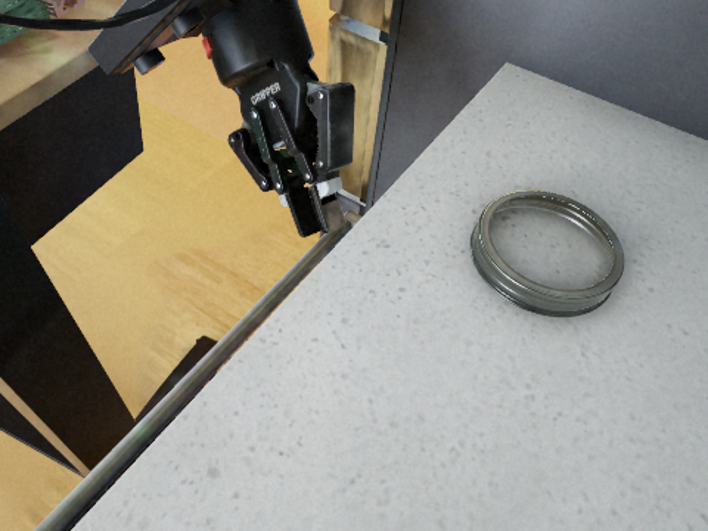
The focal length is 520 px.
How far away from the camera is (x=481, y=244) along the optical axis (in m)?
0.303

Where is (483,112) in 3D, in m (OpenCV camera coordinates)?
(0.102, -0.120, 0.412)

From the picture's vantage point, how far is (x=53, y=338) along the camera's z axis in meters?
0.608

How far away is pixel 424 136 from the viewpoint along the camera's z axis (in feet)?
1.860

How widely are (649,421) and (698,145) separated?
25.6cm

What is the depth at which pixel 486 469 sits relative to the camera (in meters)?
0.239

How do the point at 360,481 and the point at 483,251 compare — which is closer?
the point at 360,481

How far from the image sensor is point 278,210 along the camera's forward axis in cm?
156.3

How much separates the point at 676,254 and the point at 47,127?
1.805 feet

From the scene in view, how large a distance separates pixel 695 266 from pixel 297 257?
46.80 inches

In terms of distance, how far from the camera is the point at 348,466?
234 mm

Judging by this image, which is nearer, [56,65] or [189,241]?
[56,65]

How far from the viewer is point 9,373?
56.4 cm

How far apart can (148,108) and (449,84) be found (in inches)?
62.42

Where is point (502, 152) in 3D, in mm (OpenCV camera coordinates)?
(109, -83, 383)

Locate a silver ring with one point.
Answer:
(511,283)

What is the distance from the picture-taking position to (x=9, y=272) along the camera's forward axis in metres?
0.511

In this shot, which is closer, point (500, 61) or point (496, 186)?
point (496, 186)
